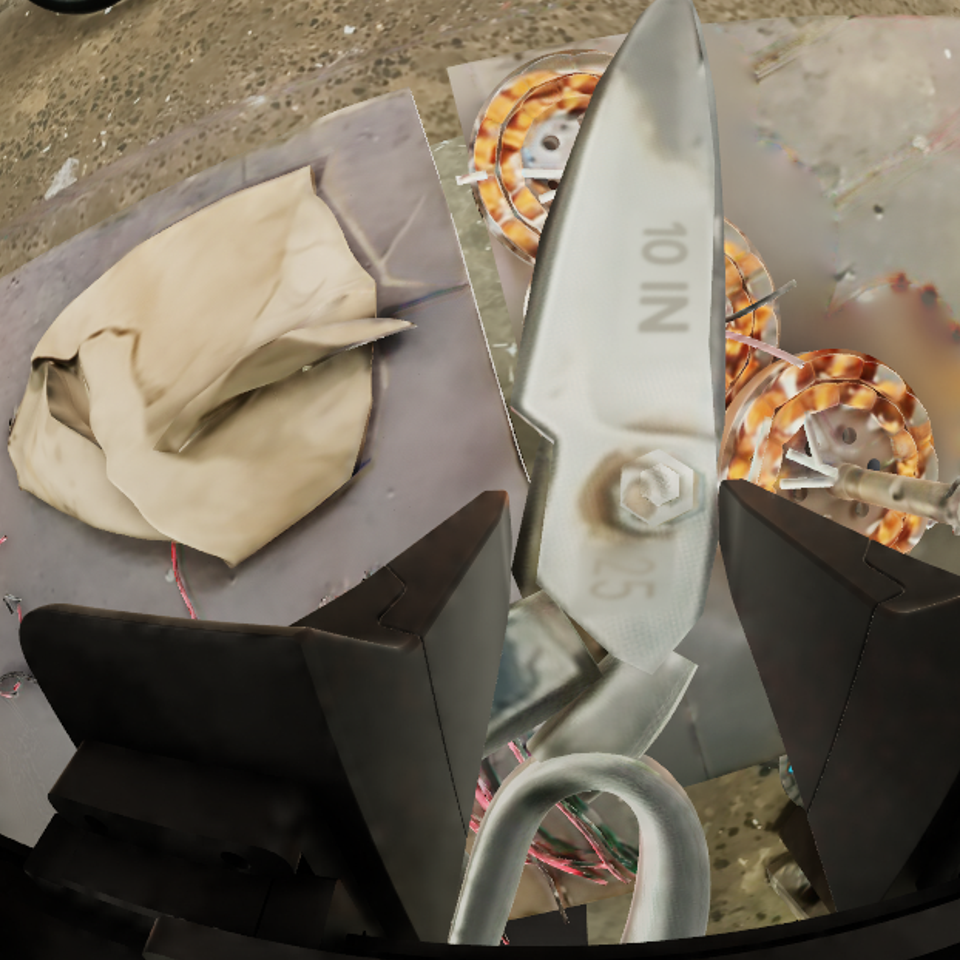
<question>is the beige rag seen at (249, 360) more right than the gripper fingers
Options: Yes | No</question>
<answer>No</answer>
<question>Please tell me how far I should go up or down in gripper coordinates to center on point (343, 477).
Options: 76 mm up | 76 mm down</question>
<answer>76 mm down</answer>
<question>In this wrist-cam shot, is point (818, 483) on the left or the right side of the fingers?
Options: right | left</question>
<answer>right</answer>
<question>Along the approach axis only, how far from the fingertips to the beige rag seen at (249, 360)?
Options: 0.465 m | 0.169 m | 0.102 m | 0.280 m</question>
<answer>0.169 m</answer>
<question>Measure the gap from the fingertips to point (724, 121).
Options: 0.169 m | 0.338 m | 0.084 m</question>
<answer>0.338 m</answer>
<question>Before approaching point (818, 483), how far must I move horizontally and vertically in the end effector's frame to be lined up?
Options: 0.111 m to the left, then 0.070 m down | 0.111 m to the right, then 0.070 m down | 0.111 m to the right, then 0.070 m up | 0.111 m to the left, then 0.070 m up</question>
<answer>0.111 m to the right, then 0.070 m down</answer>
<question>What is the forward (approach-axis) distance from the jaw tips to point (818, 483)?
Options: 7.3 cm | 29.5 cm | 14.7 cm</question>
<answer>14.7 cm</answer>
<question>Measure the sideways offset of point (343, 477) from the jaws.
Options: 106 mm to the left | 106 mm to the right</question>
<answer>106 mm to the left</answer>
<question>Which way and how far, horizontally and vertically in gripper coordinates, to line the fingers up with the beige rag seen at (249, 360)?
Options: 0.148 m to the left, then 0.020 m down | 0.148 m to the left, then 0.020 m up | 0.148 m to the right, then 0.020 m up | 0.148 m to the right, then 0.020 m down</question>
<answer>0.148 m to the left, then 0.020 m down</answer>
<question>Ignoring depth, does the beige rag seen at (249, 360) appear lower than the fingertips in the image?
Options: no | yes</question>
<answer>no</answer>
